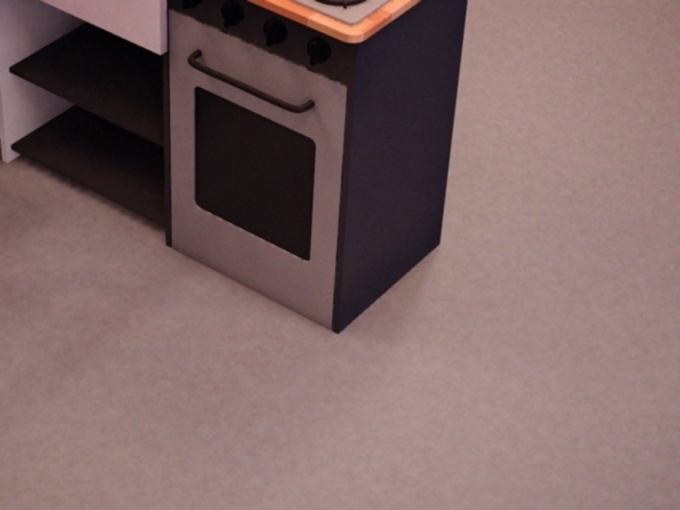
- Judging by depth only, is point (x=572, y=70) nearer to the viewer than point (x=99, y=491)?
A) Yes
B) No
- B
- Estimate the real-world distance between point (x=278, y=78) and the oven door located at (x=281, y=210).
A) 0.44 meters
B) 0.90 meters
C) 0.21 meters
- C
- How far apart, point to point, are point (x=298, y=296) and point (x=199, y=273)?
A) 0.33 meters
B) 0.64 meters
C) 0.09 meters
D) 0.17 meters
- D
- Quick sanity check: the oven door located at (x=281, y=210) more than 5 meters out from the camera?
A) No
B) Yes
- A
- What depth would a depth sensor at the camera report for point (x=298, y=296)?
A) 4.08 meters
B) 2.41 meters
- B
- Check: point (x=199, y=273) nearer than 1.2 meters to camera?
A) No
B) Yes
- A
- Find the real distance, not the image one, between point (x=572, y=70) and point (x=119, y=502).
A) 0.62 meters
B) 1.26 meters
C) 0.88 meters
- B
